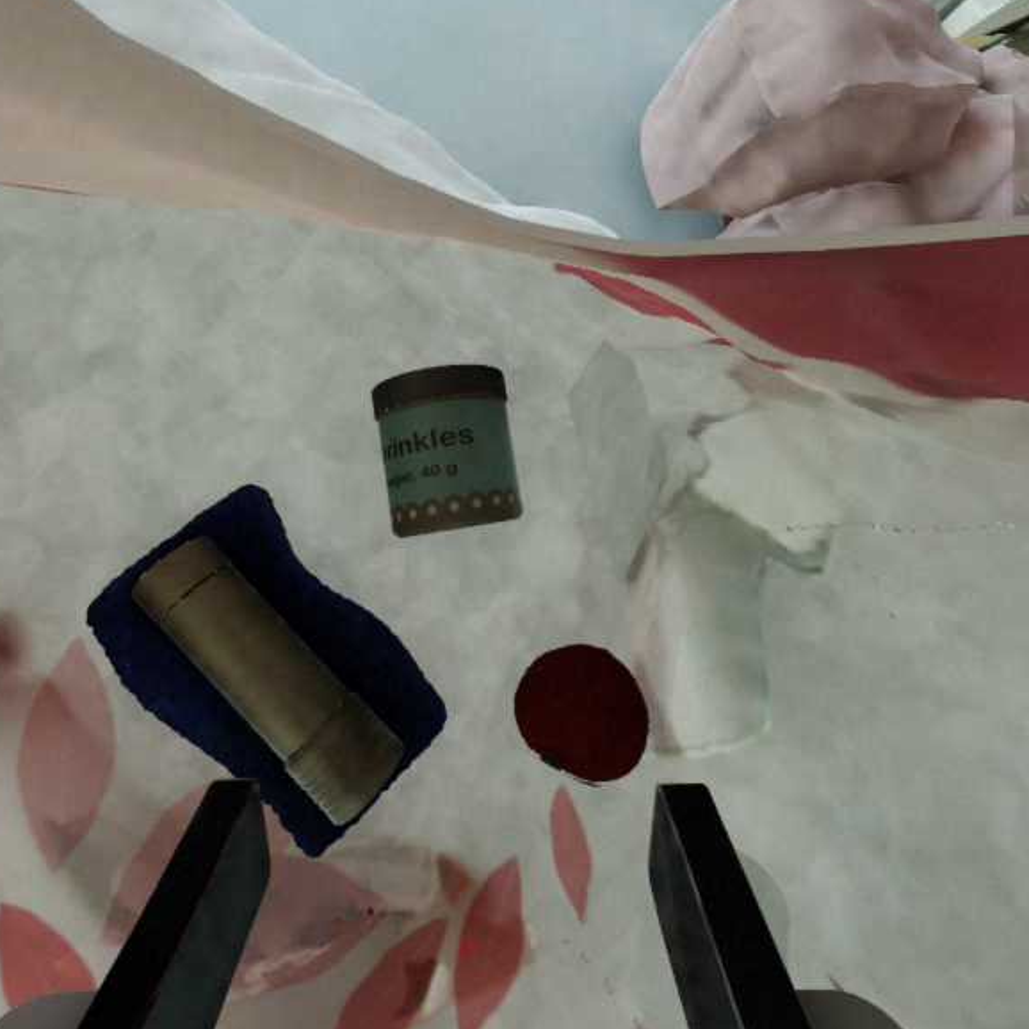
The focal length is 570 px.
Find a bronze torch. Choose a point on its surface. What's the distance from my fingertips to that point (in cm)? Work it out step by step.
Where the fingertips would meet: at (460, 793), depth ≈ 9.9 cm
Bronze torch: at (353, 761), depth ≈ 16.2 cm
Forward = object depth - fingertip depth = 16.2 - 9.9 = 6.3 cm
Right of the fingertips ≈ -3.4 cm
Down from the fingertips ≈ 3.1 cm
Distance = √(forward² + right² + down²) = √(6.3² + (-3.4)² + 3.1²) = 7.8 cm
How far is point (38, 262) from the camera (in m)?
0.22
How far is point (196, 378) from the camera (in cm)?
21.9
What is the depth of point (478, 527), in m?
0.23
